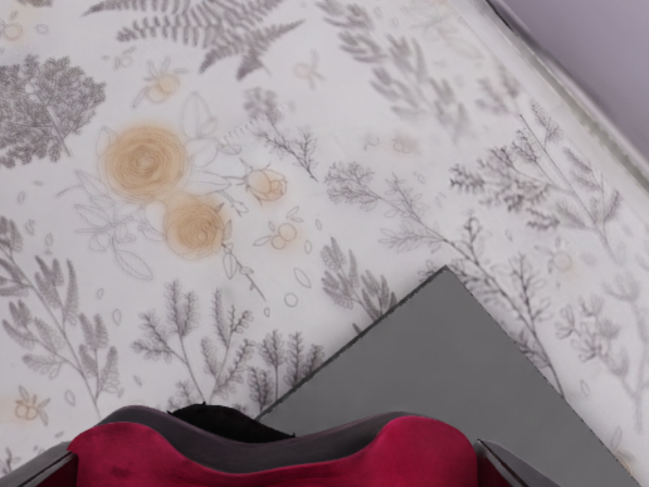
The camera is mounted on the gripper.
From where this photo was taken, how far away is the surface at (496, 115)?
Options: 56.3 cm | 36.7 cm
36.7 cm

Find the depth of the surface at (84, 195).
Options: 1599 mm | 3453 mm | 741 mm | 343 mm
343 mm

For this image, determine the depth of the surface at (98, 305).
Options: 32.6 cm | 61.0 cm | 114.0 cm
32.6 cm

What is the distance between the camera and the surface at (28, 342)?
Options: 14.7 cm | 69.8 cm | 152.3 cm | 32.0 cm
32.0 cm

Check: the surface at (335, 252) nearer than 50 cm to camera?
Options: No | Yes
Yes

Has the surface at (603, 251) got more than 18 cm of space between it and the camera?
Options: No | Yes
Yes

